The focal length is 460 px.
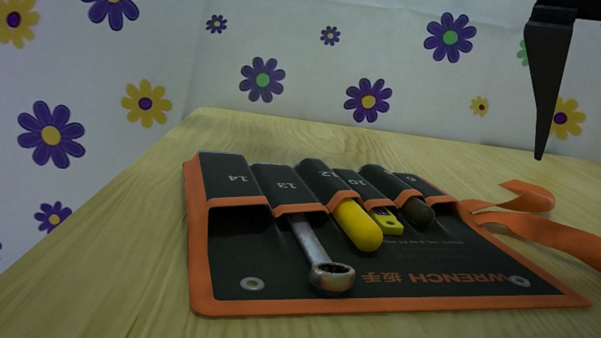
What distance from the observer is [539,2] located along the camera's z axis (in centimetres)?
24.7

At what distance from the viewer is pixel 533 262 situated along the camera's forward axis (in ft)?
0.951

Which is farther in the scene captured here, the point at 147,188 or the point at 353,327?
the point at 147,188

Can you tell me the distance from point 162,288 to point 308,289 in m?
0.065

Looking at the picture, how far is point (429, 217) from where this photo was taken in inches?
11.95

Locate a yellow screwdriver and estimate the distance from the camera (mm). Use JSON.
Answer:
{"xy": [344, 210], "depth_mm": 282}

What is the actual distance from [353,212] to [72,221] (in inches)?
6.16

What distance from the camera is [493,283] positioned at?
0.250 m

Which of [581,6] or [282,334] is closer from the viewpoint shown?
[282,334]

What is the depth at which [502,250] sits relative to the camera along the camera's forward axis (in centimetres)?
29.7

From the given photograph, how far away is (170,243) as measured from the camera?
0.245m

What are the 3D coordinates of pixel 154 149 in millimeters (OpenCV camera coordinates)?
(-130, -17, 413)

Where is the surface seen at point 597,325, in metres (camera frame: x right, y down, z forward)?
(0.145, 0.077, 0.226)

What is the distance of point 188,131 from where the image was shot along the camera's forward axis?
50.0 centimetres

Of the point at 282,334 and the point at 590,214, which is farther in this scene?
the point at 590,214

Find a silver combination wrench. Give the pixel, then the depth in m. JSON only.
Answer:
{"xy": [314, 254], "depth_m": 0.240}

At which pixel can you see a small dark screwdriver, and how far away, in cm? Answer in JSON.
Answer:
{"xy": [411, 212], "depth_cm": 31.0}

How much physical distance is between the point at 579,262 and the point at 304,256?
0.616ft

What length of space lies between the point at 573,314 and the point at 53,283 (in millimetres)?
245

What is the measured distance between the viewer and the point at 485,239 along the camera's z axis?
1.026 ft
